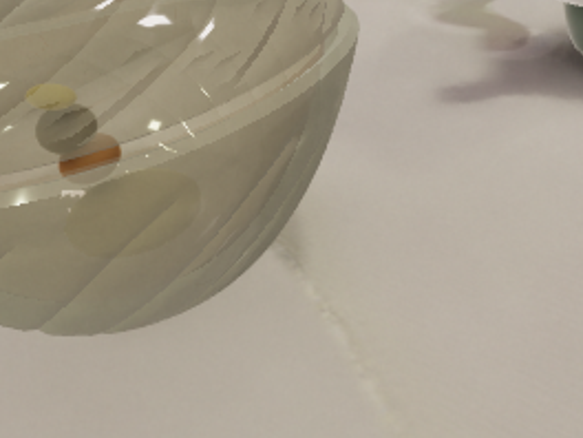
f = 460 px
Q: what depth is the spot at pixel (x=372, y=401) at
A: 9.5 cm
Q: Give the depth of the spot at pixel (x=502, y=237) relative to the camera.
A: 12.9 cm
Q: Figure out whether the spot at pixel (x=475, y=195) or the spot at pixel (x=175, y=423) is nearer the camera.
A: the spot at pixel (x=175, y=423)
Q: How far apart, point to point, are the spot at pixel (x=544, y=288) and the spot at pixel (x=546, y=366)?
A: 2.1 cm
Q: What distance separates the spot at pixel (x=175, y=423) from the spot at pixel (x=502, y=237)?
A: 9.2 cm
